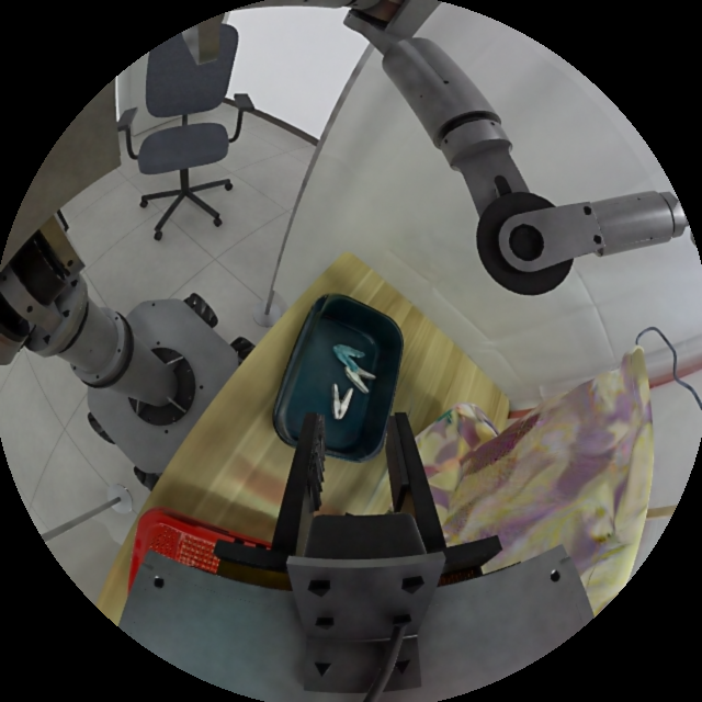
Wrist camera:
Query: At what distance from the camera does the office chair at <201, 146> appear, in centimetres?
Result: Roughly 74.9 cm from the viewpoint.
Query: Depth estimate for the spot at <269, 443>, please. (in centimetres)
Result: Around 34.1 cm.
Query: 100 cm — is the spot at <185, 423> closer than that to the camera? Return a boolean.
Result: true
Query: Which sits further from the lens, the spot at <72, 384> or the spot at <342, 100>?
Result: the spot at <72, 384>
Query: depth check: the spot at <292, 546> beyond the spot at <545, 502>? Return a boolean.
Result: false
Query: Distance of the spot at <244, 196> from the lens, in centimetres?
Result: About 132.1 cm.
